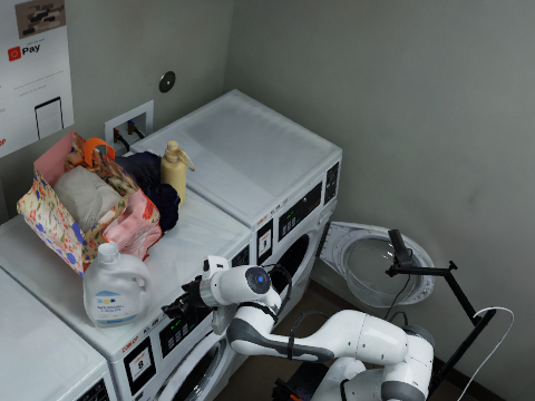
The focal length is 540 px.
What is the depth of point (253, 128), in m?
2.461
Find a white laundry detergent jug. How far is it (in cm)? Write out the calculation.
Location: (123, 301)
Edges: (83, 290), (151, 290)
Size in pixels = 151 - 83 = 68 px
Physical size ~ 19.2 cm
Depth = focal length * physical size / size in pixels = 540 * 19.2 / 68 = 152.5 cm
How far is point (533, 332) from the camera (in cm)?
254.9
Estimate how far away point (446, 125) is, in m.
2.263
